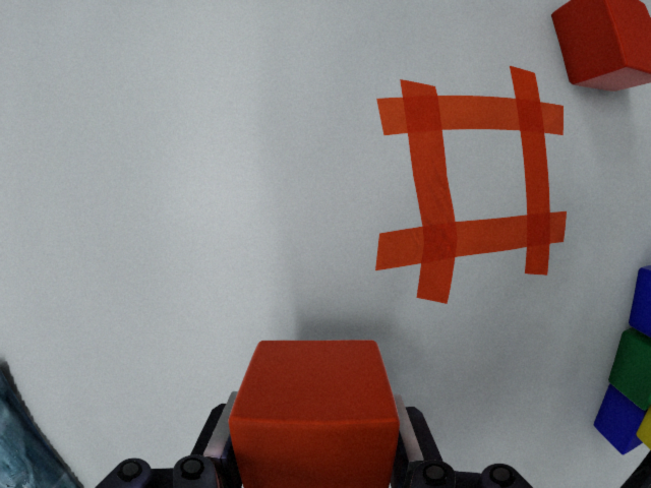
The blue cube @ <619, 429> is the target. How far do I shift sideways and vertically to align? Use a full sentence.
The lateral and vertical move bringing the gripper in line with the blue cube @ <619, 429> is 24.6 centimeters right and 9.2 centimeters down.
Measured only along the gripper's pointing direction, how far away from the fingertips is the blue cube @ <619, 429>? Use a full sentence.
Depth-wise, along the approach, the blue cube @ <619, 429> lies in front of the fingers by 1.8 centimeters.
